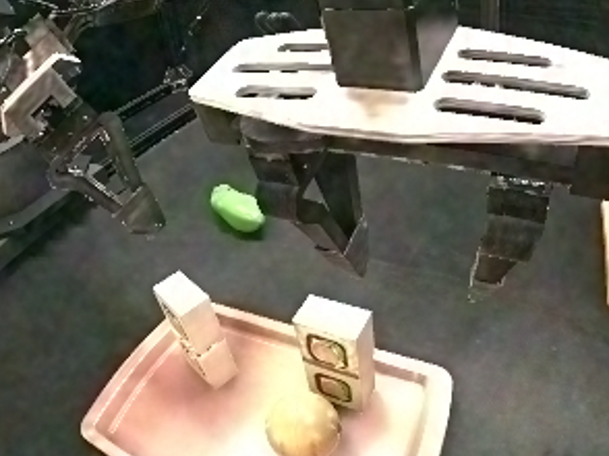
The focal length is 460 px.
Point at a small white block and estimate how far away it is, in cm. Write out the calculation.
Location: (204, 328)
Opposite edges: (171, 275), (208, 348)
Size in the image = √((208 - 171)² + (348 - 275)²) = 82 px
True size ≈ 5.0 cm
Distance from the camera = focal length × true size / size in the image = 460 × 5.0 / 82 = 28.0 cm
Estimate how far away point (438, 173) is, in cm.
48.4
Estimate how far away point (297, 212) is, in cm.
17.1
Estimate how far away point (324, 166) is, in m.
0.20
